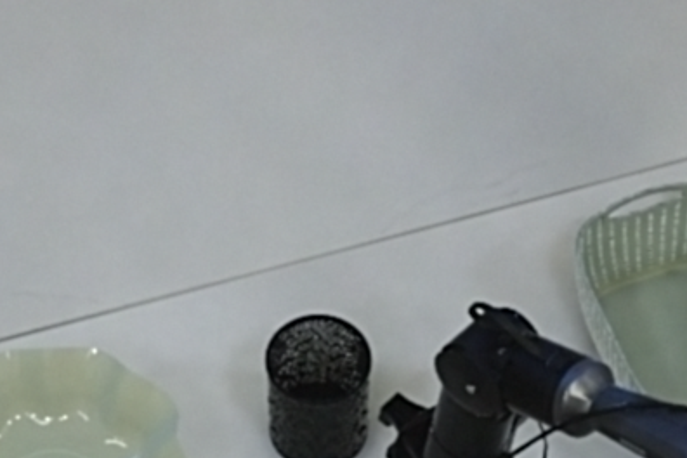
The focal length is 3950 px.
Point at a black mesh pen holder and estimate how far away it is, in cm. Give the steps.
Pixel: (314, 436)
Opposite edges: (267, 392), (369, 392)
Size in the image = 369 - 267 = 102 px
Real size ~ 8.0 cm
Distance = focal length * real size / size in the image = 3950 * 8.0 / 102 = 309.8 cm
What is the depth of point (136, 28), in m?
3.347
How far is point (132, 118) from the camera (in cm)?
330.0
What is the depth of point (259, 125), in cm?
330.0
